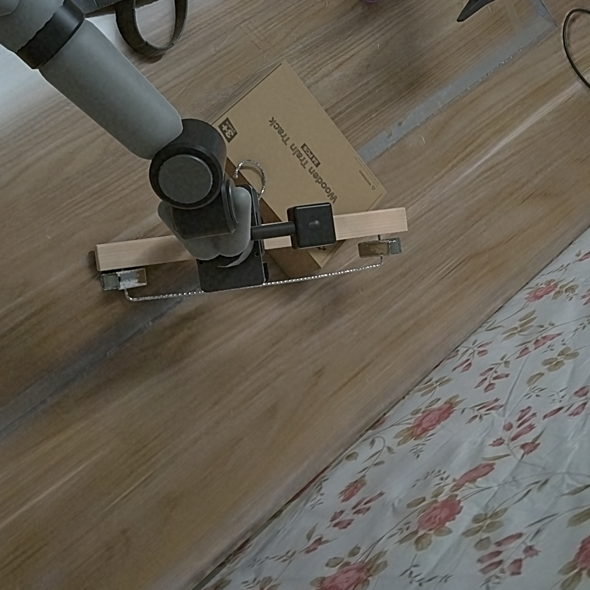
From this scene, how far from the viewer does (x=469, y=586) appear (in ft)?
3.20

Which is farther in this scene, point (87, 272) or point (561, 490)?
point (87, 272)

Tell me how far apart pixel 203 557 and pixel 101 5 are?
2.001ft

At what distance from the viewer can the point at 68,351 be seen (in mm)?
1226

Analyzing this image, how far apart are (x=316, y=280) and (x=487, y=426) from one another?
11.42 inches

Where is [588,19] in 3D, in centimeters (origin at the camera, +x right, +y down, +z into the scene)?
(44.0, -41.4, 179.2)

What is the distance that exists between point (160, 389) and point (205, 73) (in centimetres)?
37.8

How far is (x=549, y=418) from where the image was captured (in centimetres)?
118.2

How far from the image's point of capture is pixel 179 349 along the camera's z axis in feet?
4.26

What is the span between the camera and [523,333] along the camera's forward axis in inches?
57.01

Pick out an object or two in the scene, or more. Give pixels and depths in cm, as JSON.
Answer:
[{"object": "wooden bar", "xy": [149, 247], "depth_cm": 126.5}]

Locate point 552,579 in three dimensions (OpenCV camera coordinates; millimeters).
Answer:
(200, 221, 922)

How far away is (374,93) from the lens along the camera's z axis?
1.53 meters

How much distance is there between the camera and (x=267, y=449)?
1.34 m

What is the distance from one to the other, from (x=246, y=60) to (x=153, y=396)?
0.43 metres

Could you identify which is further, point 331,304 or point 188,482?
point 331,304

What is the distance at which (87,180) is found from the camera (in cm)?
127.5

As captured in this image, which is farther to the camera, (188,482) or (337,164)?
(337,164)
